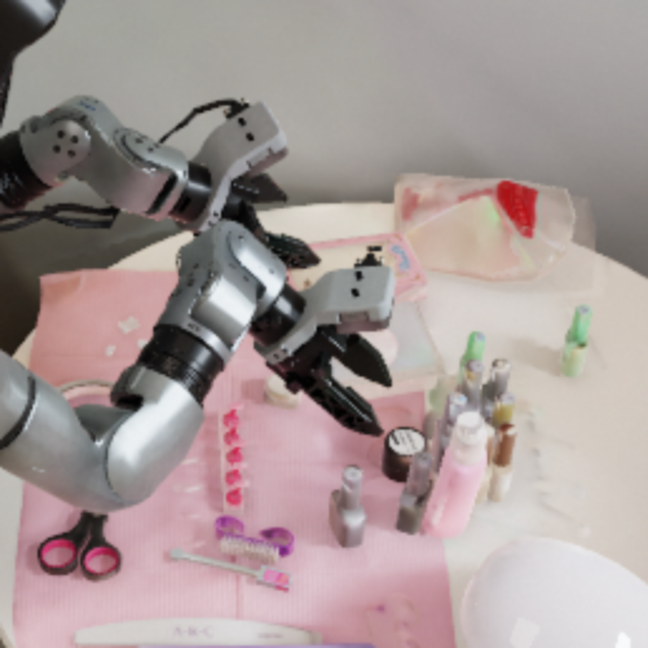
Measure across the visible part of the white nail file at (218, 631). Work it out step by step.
Real span ≈ 18.3 cm
Edges: (73, 633), (316, 630)
Span in the image = √((316 − 73)² + (633 − 630)²) = 243 px
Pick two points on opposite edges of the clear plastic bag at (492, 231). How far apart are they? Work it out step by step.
Real span ≈ 10.3 cm
Edges: (489, 288), (496, 178)
Span in the image = √((496 − 489)² + (288 − 178)²) = 110 px
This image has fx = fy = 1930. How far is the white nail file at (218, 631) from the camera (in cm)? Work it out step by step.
Depth = focal length × real span ÷ span in the image = 1930 × 18.3 ÷ 243 = 145.3 cm
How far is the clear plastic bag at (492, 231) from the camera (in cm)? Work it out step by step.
Depth = focal length × real span ÷ span in the image = 1930 × 10.3 ÷ 110 = 180.7 cm
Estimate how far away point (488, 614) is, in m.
1.366
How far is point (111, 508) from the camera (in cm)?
134.9
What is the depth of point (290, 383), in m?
1.478
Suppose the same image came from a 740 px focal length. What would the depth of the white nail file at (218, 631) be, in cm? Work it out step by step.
Depth = focal length × real span ÷ span in the image = 740 × 18.3 ÷ 243 = 55.7 cm
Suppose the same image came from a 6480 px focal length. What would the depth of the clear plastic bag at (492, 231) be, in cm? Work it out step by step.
Depth = focal length × real span ÷ span in the image = 6480 × 10.3 ÷ 110 = 606.8 cm
